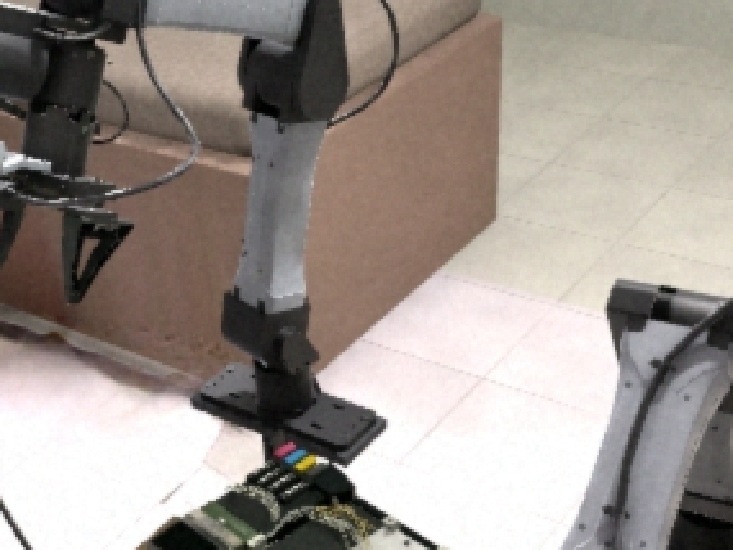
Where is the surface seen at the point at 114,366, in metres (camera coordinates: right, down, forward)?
(-0.533, 0.192, 2.604)

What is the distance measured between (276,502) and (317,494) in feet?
0.15

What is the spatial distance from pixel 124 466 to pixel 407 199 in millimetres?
821

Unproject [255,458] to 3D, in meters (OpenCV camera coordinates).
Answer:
(-0.206, 0.343, 2.316)

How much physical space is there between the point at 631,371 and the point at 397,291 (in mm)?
1956

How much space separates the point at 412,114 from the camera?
2581 millimetres

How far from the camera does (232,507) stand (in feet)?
3.68

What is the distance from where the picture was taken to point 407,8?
2538mm

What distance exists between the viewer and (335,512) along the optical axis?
3.686 feet

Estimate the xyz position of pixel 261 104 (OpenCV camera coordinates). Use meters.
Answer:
(-0.102, -0.165, 1.218)

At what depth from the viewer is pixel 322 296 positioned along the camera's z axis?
8.073ft

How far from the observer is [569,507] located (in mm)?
2175

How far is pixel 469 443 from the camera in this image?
233.8 cm

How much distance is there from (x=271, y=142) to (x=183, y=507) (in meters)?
1.16

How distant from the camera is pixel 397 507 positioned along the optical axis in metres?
2.19

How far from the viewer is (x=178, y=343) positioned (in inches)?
98.89
